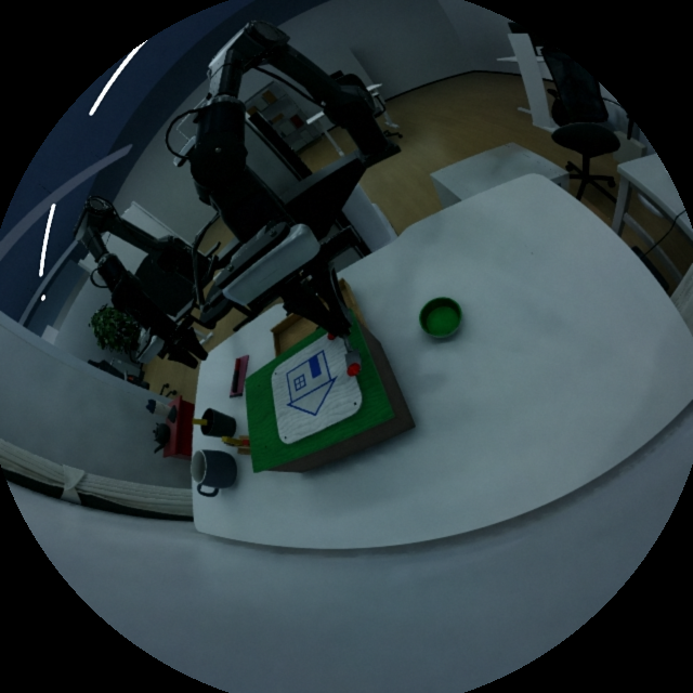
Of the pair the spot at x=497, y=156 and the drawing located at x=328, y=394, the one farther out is the spot at x=497, y=156.
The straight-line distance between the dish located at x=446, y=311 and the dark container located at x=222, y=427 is 0.537 metres.
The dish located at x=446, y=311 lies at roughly 0.396 metres from the camera.
